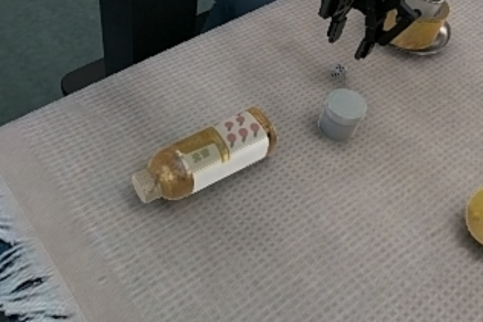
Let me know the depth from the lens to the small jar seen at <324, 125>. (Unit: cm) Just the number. 67.6
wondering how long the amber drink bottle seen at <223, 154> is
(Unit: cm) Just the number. 15.6
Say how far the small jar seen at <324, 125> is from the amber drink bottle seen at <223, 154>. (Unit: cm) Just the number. 16.5
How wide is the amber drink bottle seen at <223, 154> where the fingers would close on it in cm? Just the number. 6.3
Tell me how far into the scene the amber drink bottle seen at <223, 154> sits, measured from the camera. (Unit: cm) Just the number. 59.2
